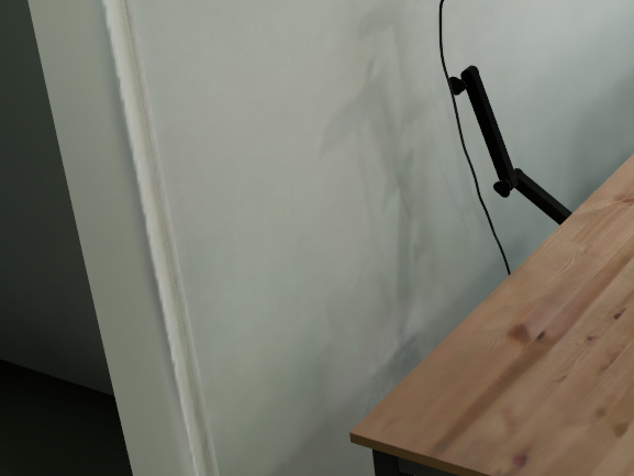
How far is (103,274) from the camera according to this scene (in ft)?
7.717

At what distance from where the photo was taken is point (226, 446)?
2538mm

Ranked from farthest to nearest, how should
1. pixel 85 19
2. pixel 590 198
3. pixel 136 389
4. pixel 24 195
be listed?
pixel 24 195 > pixel 590 198 > pixel 136 389 > pixel 85 19

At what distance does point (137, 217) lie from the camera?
2.242 metres

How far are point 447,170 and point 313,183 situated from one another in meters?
0.460

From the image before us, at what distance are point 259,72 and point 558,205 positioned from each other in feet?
2.406

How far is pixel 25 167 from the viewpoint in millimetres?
3565

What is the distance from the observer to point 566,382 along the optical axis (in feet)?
7.652

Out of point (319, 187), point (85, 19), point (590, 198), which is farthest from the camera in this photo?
point (590, 198)

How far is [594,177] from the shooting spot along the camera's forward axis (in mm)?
3571

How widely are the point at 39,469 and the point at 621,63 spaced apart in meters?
1.644

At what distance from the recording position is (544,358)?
7.854 ft

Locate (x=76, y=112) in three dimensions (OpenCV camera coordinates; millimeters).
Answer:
(-343, -179, 2214)

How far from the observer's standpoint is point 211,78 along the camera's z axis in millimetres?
2317

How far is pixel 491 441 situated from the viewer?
2.223m

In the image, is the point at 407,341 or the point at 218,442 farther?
the point at 407,341

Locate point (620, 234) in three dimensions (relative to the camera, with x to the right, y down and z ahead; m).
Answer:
(0.538, -0.006, 2.710)

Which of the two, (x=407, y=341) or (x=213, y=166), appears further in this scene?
(x=407, y=341)

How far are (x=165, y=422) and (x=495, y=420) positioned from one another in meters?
0.534

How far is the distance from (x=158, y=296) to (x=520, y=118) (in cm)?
115.8

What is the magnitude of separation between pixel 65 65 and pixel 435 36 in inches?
34.73

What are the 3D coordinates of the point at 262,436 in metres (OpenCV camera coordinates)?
(-0.094, 0.339, 2.619)
